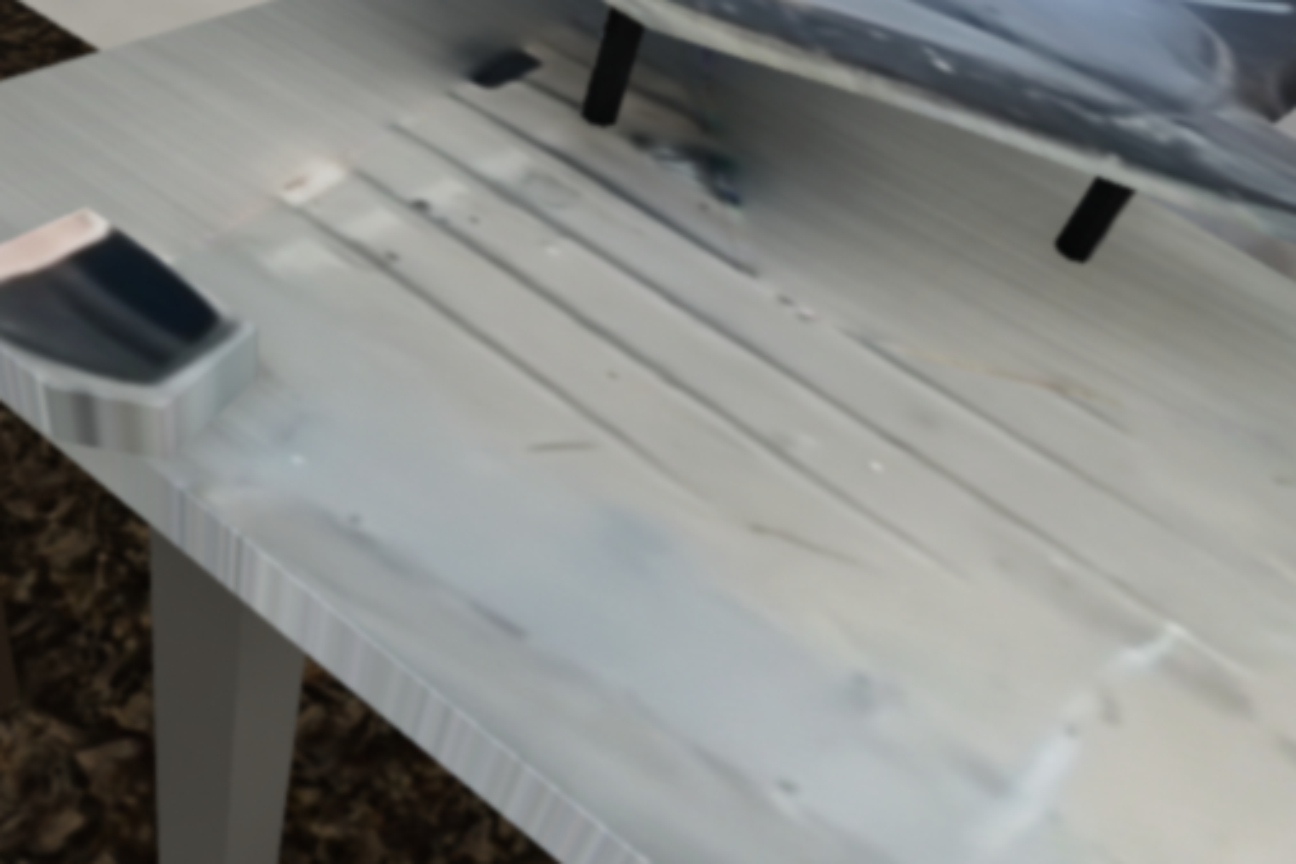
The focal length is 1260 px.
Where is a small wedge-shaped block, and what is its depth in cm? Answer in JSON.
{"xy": [100, 295], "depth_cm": 32.6}
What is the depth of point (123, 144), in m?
0.398
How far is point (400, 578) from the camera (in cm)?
31.0
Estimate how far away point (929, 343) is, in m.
0.406
